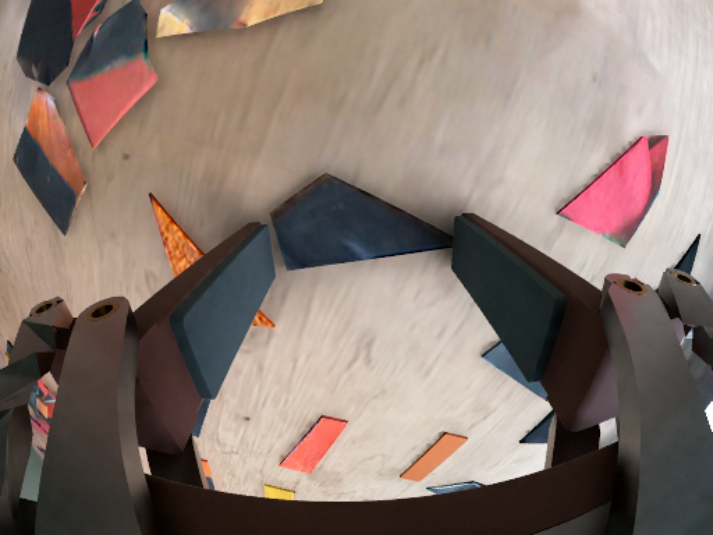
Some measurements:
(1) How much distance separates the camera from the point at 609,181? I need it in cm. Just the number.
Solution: 9.2
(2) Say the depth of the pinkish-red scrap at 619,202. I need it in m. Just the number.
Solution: 0.095
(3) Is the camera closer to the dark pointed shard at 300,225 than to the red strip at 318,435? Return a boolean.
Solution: True
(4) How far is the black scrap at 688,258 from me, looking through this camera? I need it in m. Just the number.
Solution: 0.105
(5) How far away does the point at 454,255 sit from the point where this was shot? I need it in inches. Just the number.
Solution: 4.0
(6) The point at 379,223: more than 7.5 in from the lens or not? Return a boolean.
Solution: False
